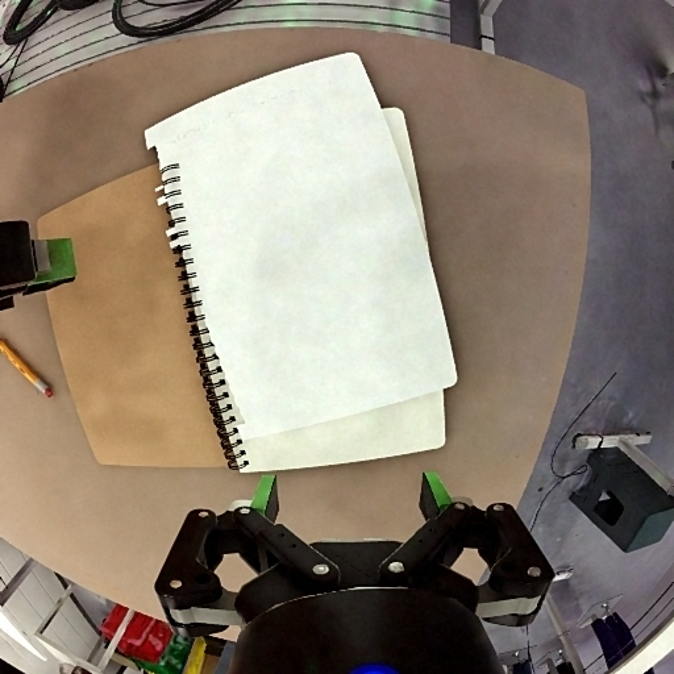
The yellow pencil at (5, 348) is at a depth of 8.2 inches.
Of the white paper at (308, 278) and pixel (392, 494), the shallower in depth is the white paper at (308, 278).
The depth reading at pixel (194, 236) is 7.0 inches.
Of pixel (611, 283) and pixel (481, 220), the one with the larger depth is pixel (611, 283).
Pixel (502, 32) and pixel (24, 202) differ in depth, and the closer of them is pixel (24, 202).
